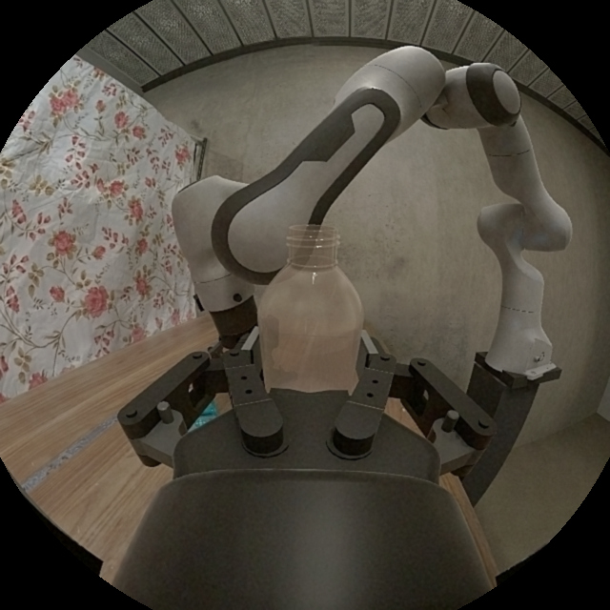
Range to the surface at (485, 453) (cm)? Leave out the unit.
37.9

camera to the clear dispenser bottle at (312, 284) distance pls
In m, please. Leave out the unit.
0.107

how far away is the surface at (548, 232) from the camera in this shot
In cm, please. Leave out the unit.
27.6

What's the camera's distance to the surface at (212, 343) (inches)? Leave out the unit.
24.9

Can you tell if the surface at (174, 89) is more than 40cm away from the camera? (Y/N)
Y

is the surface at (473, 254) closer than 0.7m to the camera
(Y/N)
N

